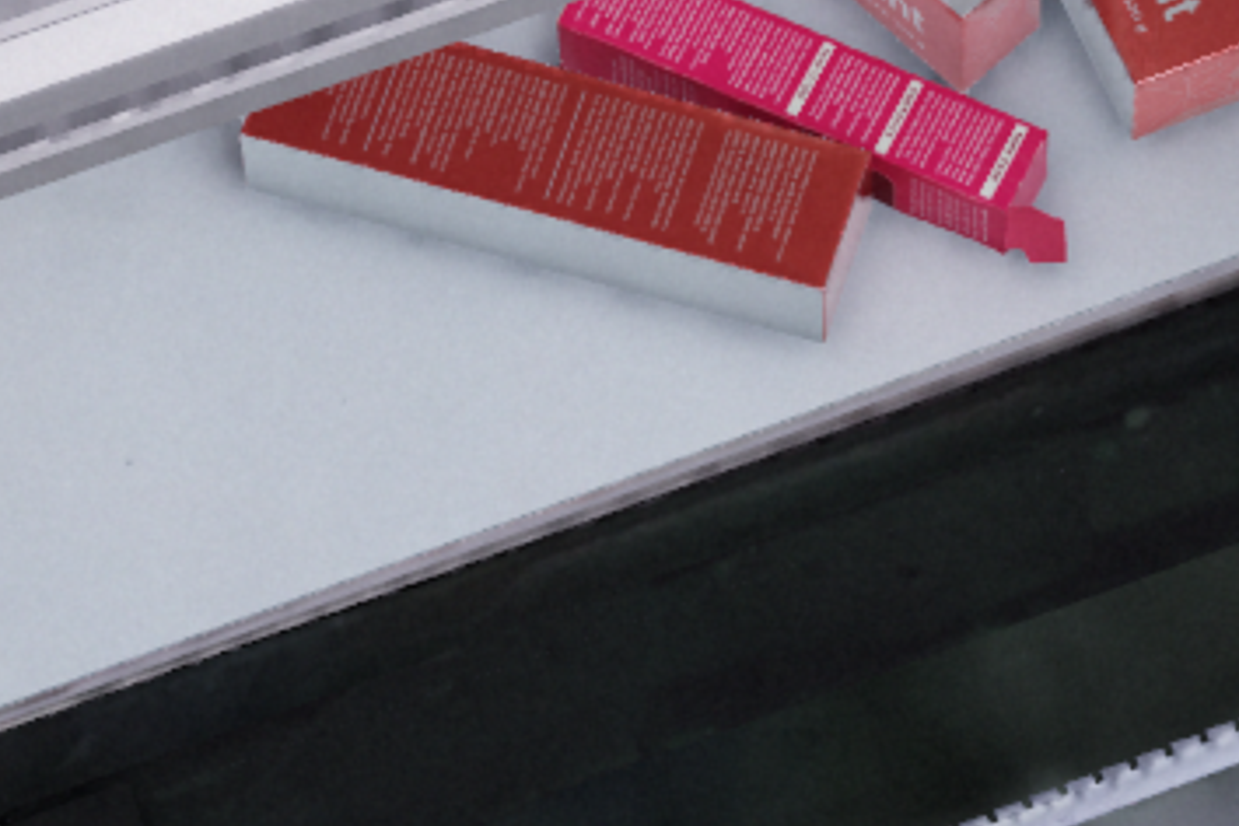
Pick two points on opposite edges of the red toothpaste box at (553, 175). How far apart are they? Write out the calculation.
True size ≈ 6.5 cm
Opposite edges: (530, 265), (581, 74)
Apparent size = √((581 − 530)² + (265 − 74)²) = 198 px
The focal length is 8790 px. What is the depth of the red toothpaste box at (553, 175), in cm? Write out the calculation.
Depth = focal length × true size / apparent size = 8790 × 6.5 / 198 = 288.6 cm
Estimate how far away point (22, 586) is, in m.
2.79
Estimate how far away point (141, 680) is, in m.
2.80
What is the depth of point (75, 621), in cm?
278.8
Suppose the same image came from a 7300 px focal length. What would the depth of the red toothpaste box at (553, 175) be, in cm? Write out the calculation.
Depth = focal length × true size / apparent size = 7300 × 6.5 / 198 = 239.6 cm
